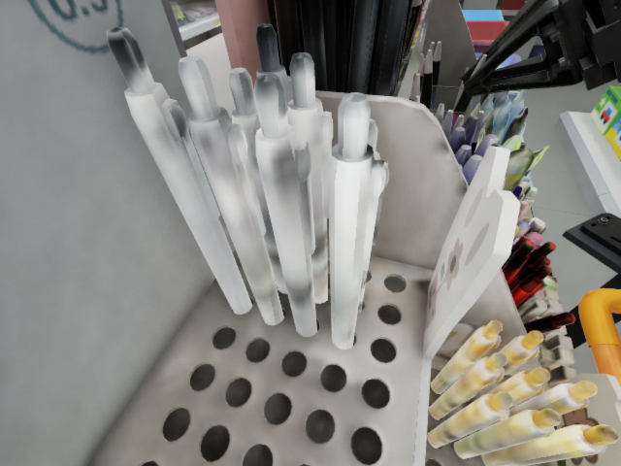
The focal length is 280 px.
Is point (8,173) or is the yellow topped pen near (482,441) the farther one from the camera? yellow topped pen near (482,441)
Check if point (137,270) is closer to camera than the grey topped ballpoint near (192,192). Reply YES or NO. NO
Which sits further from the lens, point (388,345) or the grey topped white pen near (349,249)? point (388,345)
